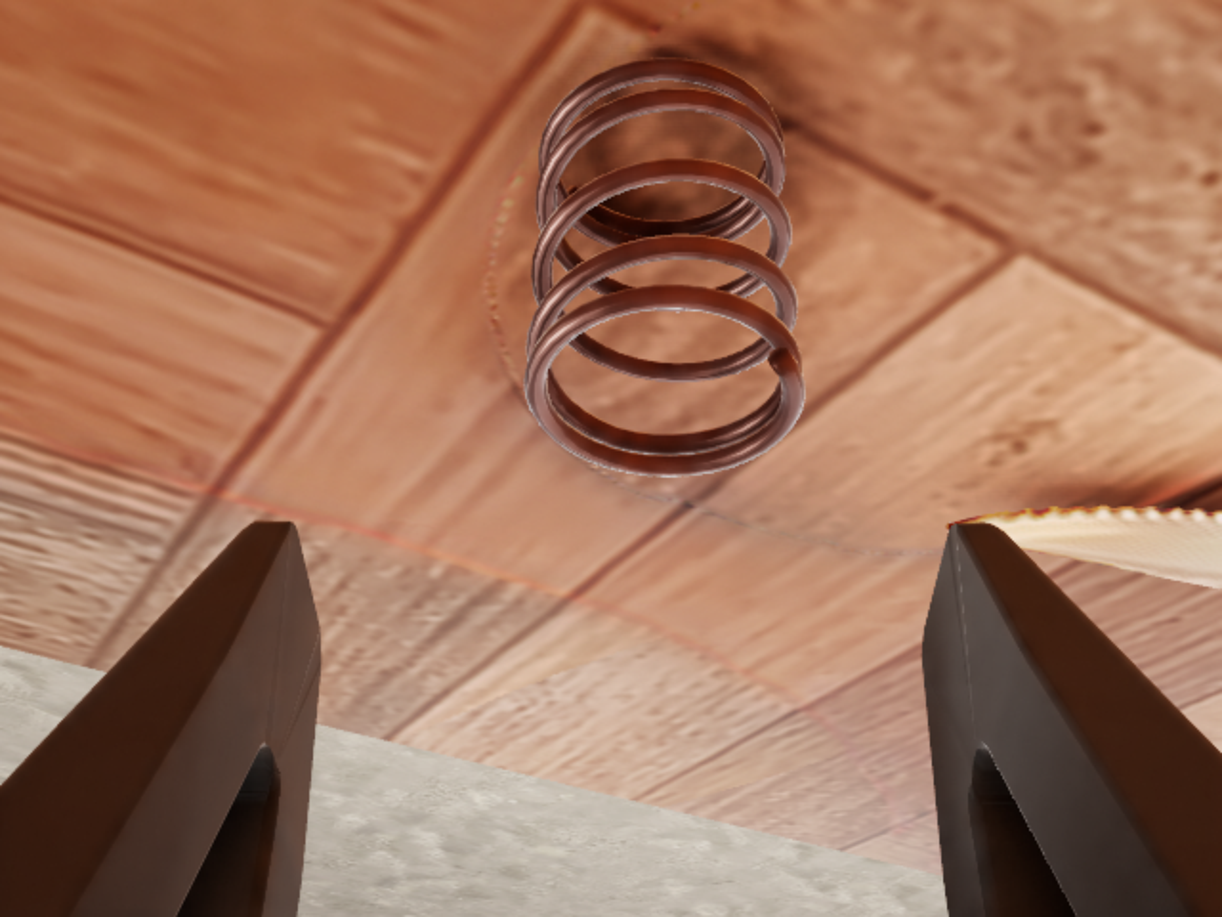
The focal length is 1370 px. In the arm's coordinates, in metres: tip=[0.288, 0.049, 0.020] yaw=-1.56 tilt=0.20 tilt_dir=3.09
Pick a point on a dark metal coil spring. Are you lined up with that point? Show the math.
Dark metal coil spring: at (758, 123)
Spot straight below the gripper: (626, 149)
Offset right in the picture ≈ 0.011 m
Offset up in the picture ≈ 0.008 m
Picture right, in the arm's axes = (cos(yaw), sin(yaw)) = (cos(-1.56), sin(-1.56)) = (0.011, -1.000)
Picture up, in the arm's axes = (-sin(yaw), cos(yaw)) = (1.000, 0.011)
Move = offset right × picture right + offset up × picture up = 0.011 × (0.011, -1.000) + 0.008 × (1.000, 0.011) = (0.008, -0.011) m
New position = tip + move = (0.288, 0.049) + (0.008, -0.011) = (0.296, 0.038) m
Distance to move = √(0.008² + (-0.011)²) = 0.014 m
Lined up (within 0.02 m)? 0.014 < 0.02, so yes
